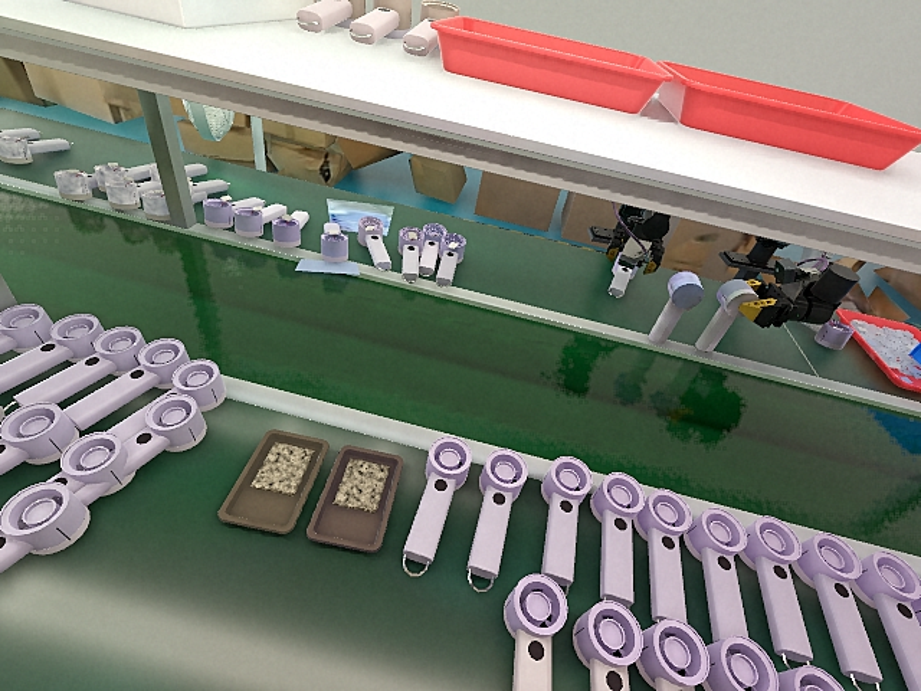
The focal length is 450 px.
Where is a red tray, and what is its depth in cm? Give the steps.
Pixel: (497, 56)
Edges: (439, 40), (657, 89)
Size in pixels = sqrt((657 - 439)^2 + (89 - 40)^2) = 223 px
Physical size: about 27.8 cm
Distance from the camera = focal length * physical size / size in pixels = 450 * 27.8 / 223 = 56.1 cm
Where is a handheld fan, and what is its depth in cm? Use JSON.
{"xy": [730, 295], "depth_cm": 93.7}
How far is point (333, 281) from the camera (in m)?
1.05
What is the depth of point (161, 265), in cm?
98.5
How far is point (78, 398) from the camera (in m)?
0.68
